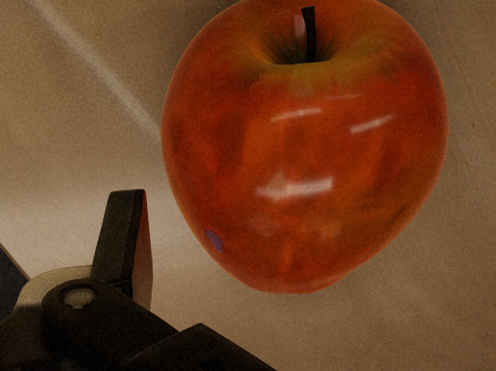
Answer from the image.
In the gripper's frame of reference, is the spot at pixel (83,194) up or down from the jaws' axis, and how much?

down: 3.5 cm

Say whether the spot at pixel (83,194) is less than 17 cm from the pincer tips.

yes

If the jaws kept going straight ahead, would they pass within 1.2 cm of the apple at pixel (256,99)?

no

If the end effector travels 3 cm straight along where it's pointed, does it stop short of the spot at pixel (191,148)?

no

